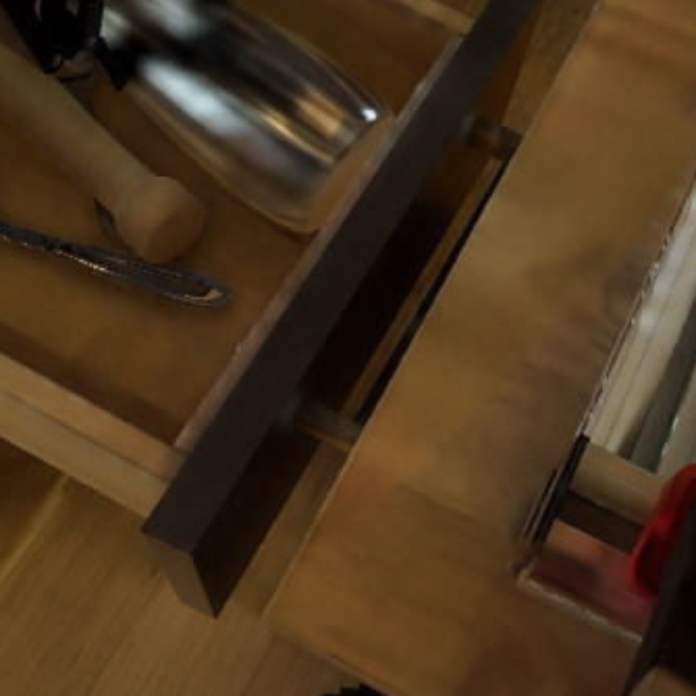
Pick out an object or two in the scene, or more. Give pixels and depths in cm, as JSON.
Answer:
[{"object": "wooden rolling pin", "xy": [150, 229], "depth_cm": 45.4}]

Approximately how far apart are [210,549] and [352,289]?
11.0cm

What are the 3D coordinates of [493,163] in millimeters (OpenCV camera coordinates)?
(199, -250, 1257)

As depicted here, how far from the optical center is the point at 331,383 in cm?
42.8

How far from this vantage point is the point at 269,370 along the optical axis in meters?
0.352

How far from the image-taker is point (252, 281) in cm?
49.1

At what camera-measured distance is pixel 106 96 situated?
0.530 metres

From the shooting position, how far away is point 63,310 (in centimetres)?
47.8

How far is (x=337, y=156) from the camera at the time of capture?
436mm

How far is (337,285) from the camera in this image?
1.206 ft

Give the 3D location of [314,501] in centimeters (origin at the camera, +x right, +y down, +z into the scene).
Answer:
(-3.4, 17.0, 106.2)

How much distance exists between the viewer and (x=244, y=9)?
1.505ft
